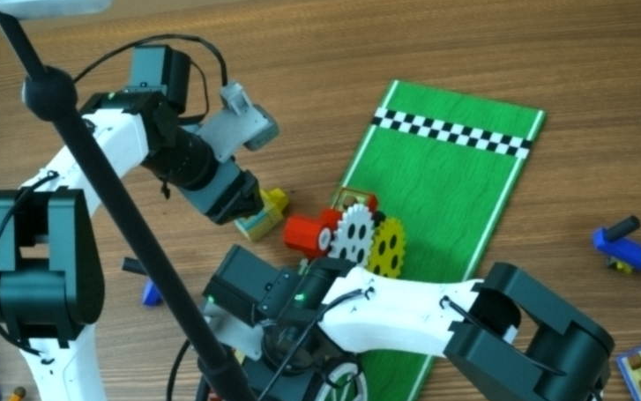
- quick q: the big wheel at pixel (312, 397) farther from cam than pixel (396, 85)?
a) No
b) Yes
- a
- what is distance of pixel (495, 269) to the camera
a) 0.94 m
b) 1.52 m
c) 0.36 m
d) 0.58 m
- b
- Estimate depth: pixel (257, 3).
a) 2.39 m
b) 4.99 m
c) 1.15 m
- a
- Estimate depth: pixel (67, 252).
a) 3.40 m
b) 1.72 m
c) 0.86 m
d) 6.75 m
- b
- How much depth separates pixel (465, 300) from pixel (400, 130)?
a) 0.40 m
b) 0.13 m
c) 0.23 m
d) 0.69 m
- d
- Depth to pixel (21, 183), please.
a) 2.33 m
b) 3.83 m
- a
